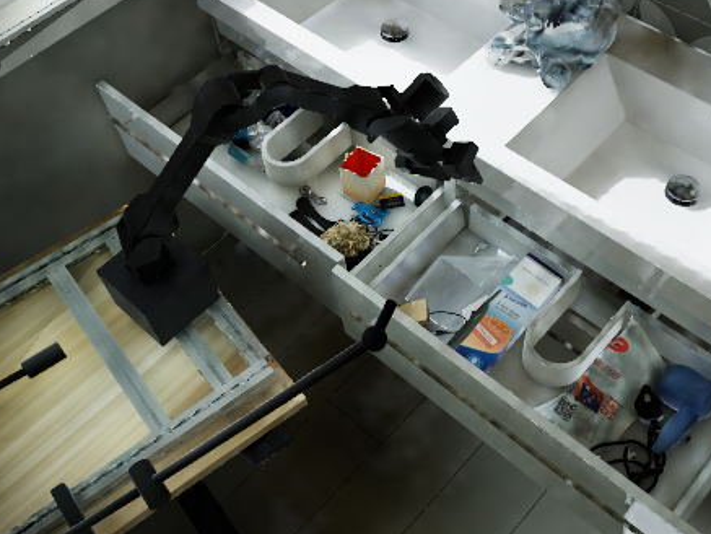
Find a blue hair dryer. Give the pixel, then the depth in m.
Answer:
[682, 394], 1.450 m

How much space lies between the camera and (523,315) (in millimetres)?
1566

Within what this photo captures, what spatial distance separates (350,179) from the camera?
1779 mm

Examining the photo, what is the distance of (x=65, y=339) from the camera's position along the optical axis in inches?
60.97

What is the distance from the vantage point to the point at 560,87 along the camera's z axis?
1.608m

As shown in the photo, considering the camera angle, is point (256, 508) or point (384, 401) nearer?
point (256, 508)

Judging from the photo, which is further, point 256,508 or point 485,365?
point 256,508

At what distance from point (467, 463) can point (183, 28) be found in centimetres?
128.4

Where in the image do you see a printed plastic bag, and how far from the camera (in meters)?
(584, 402), 1.462 meters

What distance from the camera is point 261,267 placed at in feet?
8.272

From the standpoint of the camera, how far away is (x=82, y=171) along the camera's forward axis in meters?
1.957

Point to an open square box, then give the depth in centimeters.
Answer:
[365,186], 176.5 centimeters

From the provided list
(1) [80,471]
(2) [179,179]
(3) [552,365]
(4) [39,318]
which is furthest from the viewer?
(4) [39,318]

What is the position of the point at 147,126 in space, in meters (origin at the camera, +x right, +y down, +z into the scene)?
(-0.445, -0.301, 1.772)

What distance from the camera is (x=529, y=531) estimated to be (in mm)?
2011

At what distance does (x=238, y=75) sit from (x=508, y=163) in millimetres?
542

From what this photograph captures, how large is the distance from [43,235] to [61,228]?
4.8 cm

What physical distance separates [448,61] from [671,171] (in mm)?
548

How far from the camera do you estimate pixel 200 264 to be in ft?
4.727

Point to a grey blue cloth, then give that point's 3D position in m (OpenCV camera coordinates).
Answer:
[581,18], at (0.435, -0.478, 1.589)

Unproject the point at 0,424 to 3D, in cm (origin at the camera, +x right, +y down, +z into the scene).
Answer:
(-62.5, 27.7, 145.6)
